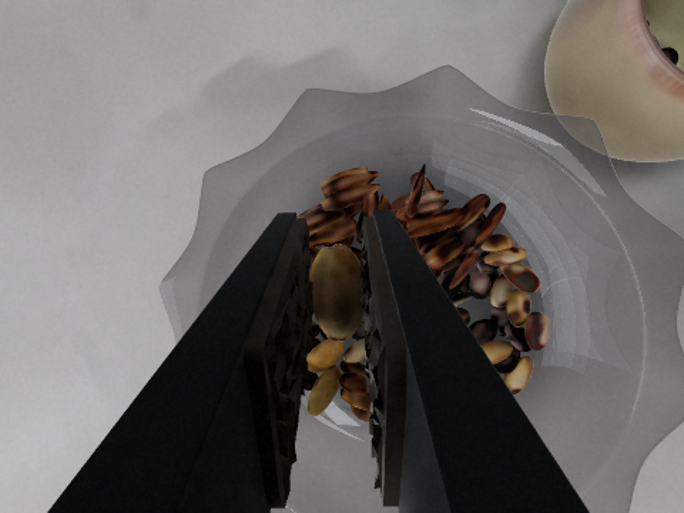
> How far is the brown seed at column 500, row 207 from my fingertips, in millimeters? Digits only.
97
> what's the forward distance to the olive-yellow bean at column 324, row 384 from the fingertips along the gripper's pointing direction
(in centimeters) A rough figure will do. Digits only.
6
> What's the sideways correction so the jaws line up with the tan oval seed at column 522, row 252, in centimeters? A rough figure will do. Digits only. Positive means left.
-8
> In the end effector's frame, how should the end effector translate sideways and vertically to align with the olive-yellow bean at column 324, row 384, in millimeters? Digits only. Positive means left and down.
[6, 85]
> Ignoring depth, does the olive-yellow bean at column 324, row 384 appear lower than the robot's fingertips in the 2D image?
yes
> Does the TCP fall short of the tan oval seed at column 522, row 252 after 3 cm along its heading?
yes
